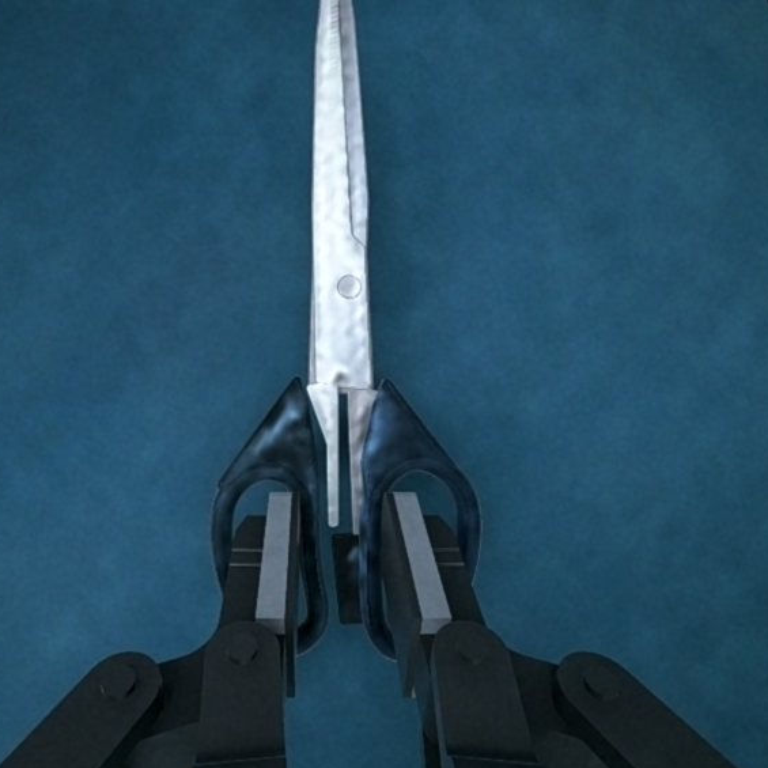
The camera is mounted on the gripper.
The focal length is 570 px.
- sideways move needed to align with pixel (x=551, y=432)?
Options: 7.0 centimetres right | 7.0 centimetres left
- 7.0 centimetres right
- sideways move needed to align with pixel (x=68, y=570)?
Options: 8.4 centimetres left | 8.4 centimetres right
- 8.4 centimetres left
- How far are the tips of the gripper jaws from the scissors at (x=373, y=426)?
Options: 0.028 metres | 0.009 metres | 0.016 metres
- 0.028 metres
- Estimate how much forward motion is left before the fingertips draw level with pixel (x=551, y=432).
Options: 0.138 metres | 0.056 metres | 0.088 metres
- 0.056 metres
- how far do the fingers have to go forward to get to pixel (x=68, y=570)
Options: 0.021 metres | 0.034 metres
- 0.034 metres
